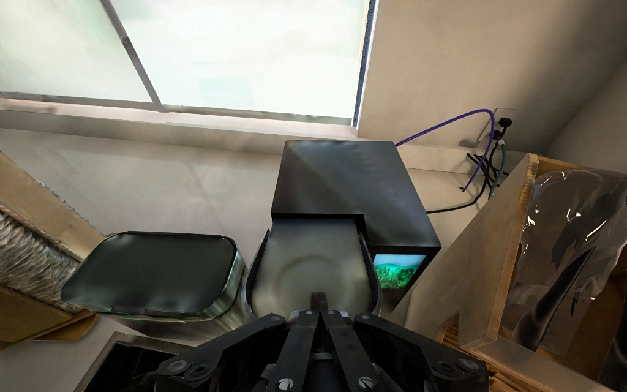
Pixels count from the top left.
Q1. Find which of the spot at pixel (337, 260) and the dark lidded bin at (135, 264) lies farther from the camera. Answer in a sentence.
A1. Between the spot at pixel (337, 260) and the dark lidded bin at (135, 264), the object deeper in the scene is the dark lidded bin at (135, 264).

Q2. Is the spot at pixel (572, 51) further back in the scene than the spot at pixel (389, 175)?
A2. yes

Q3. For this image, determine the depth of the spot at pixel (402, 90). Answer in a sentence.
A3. The spot at pixel (402, 90) lies at roughly 69.0 centimeters from the camera.

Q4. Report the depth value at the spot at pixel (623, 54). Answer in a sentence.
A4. Relative to the camera, the spot at pixel (623, 54) sits at a depth of 55.0 centimeters.

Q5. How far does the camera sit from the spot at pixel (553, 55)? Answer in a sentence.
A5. The range from the camera to the spot at pixel (553, 55) is 57.2 centimeters.

